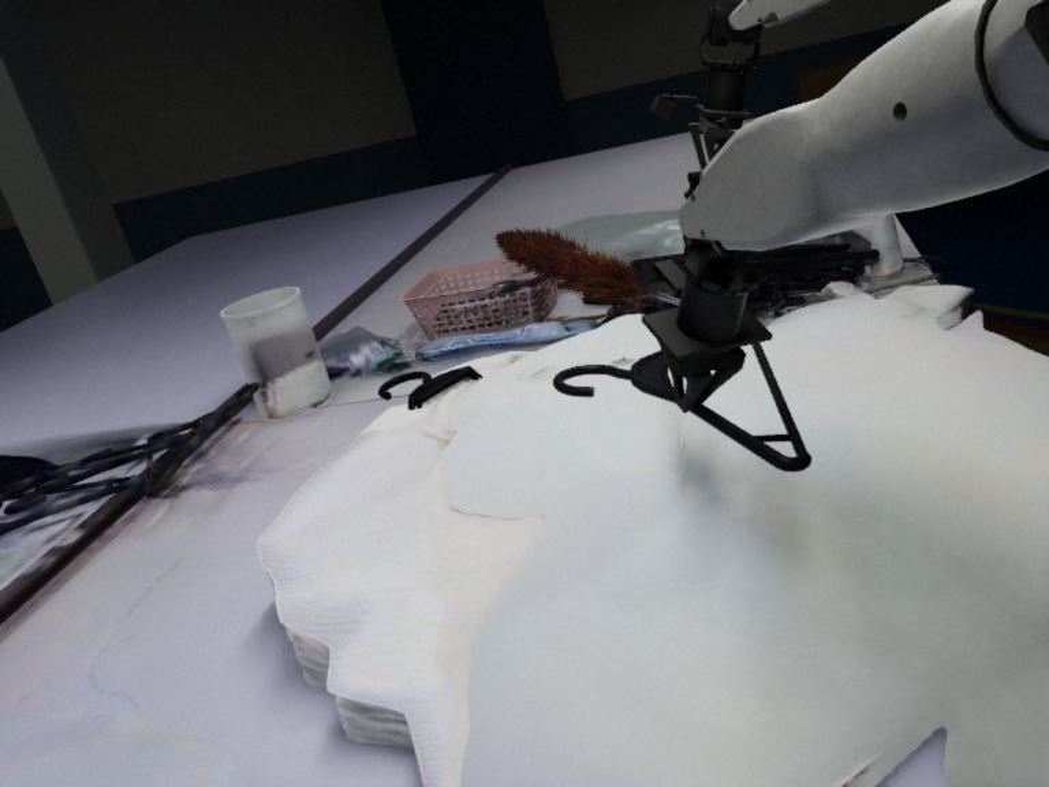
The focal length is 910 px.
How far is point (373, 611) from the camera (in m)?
0.89
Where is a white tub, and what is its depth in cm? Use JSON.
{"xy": [286, 360], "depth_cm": 166.1}
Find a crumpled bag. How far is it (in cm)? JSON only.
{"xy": [364, 346], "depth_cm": 181.7}
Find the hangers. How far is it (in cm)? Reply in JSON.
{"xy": [156, 487], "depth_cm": 136.0}
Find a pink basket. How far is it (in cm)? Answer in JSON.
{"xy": [410, 297], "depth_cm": 192.4}
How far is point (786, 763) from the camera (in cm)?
66.1
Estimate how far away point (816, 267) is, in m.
1.64
